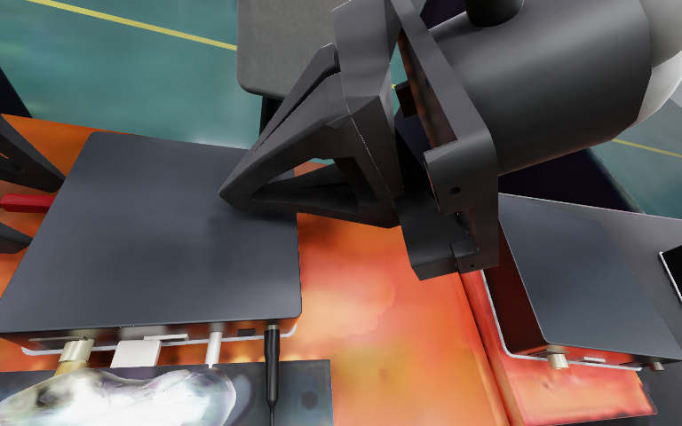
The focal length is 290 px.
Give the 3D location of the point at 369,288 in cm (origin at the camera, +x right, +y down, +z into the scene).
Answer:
(1.8, 4.7, 18.0)

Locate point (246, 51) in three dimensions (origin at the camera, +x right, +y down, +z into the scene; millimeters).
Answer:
(-117, -201, 359)

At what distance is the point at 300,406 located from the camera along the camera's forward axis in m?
0.12

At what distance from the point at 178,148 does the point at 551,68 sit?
6.65 inches

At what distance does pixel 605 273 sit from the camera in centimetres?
19.4

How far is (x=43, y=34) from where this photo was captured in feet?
4.40

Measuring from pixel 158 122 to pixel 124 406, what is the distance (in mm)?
1419

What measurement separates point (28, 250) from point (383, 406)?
0.547ft

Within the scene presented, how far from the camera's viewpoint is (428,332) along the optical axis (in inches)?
6.88

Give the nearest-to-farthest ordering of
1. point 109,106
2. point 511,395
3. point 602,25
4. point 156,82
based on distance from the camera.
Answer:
point 602,25 → point 511,395 → point 109,106 → point 156,82

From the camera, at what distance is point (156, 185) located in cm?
14.4

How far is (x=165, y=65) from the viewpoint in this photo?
146.8cm

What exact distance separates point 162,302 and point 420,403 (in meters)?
0.13

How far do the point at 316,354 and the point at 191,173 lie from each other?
0.12 metres

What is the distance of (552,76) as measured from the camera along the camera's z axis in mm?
75

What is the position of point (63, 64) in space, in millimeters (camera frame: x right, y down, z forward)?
(-1220, -654, 1272)

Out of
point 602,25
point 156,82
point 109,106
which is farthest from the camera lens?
point 156,82

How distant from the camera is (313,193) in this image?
0.13 metres

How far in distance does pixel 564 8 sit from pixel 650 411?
0.24 metres

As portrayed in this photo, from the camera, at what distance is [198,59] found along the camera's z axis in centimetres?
157.2

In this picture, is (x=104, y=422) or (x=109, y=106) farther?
(x=109, y=106)

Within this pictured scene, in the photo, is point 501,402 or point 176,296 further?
point 501,402

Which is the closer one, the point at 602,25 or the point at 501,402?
the point at 602,25
